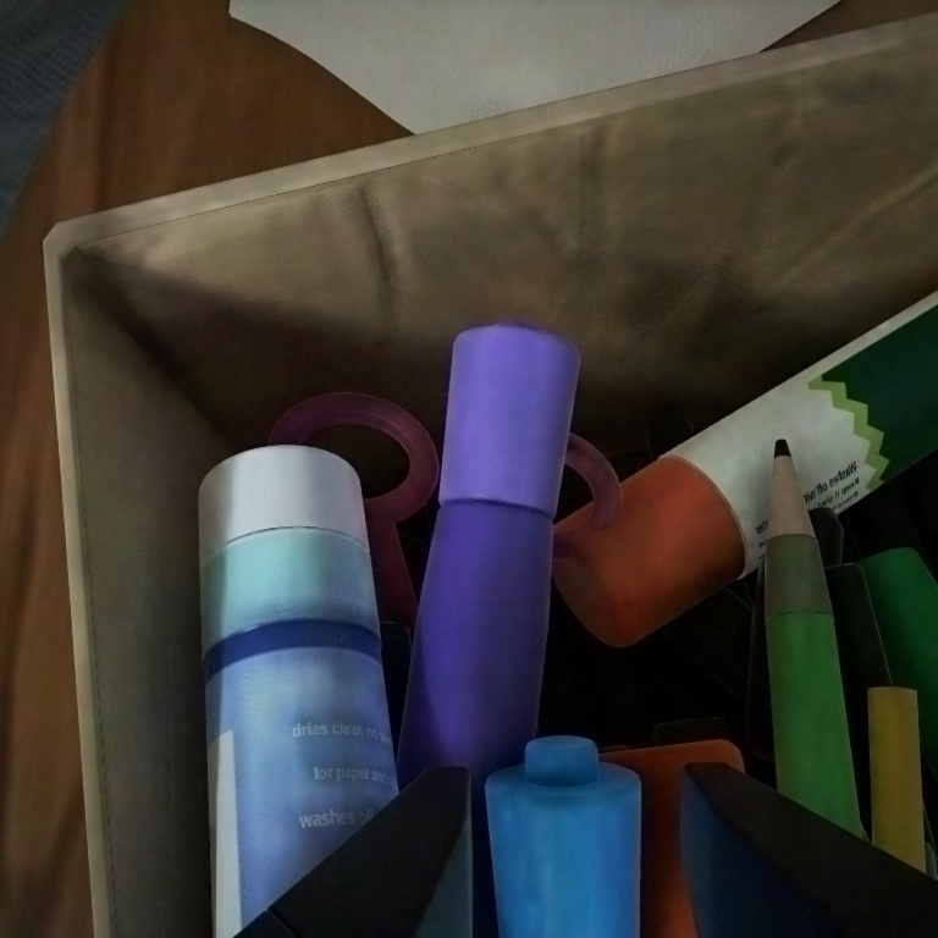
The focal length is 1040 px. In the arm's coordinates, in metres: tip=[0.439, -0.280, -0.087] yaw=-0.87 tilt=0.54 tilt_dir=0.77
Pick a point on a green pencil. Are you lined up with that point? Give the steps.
Green pencil: pixel (798, 726)
Spot straight below the gripper: (573, 818)
Gap right in the picture ~ 0.030 m
Gap up in the picture ~ 0.012 m
Picture right, in the arm's axes = (cos(yaw), sin(yaw)) = (cos(-0.87), sin(-0.87)) = (0.645, -0.764)
Picture up, in the arm's axes = (-sin(yaw), cos(yaw)) = (0.764, 0.645)
Move = gap right * picture right + gap up * picture up = 0.030 * (0.645, -0.764) + 0.012 * (0.764, 0.645) = (0.029, -0.015) m
Target = tip + move = (0.439, -0.280) + (0.029, -0.015) = (0.468, -0.295) m
Distance to move = sqrt(0.029**2 + (-0.015)**2) = 0.033 m
Lined up (within 0.02 m)? 0.033 >= 0.02, so no
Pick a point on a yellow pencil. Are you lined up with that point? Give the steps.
Yellow pencil: pixel (898, 792)
Spot straight below the gripper: (573, 818)
Gap right in the picture ~ 0.042 m
Gap up in the picture ~ 0.003 m
Picture right, in the arm's axes = (cos(yaw), sin(yaw)) = (cos(-0.87), sin(-0.87)) = (0.645, -0.764)
Picture up, in the arm's axes = (-sin(yaw), cos(yaw)) = (0.764, 0.645)
Move = gap right * picture right + gap up * picture up = 0.042 * (0.645, -0.764) + 0.003 * (0.764, 0.645) = (0.029, -0.030) m
Target = tip + move = (0.439, -0.280) + (0.029, -0.030) = (0.468, -0.310) m
Distance to move = sqrt(0.029**2 + (-0.030)**2) = 0.042 m
Lined up (within 0.02 m)? 0.042 >= 0.02, so no
